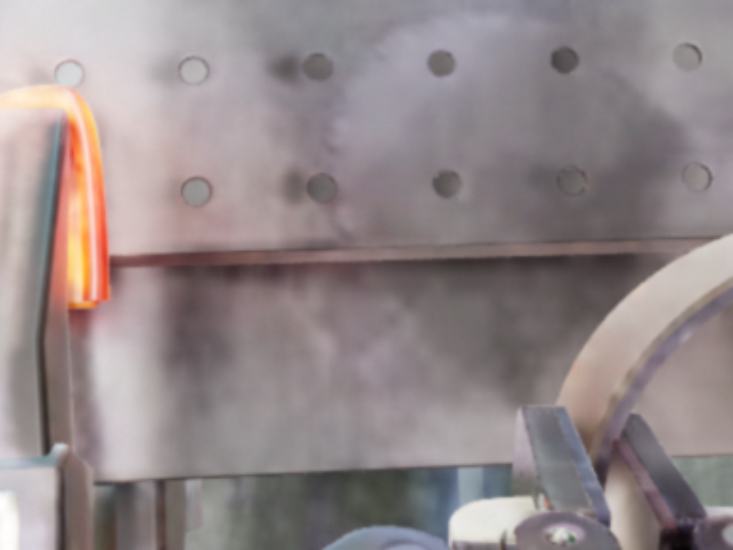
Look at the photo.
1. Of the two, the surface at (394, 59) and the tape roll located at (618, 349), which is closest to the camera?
The tape roll located at (618, 349).
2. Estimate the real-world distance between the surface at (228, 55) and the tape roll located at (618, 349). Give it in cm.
Approximately 11.1 cm.
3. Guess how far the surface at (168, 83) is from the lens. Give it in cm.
That's 23.0 cm.
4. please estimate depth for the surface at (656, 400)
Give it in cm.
23.4 cm from the camera.
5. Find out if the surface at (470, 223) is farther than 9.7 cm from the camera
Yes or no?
yes
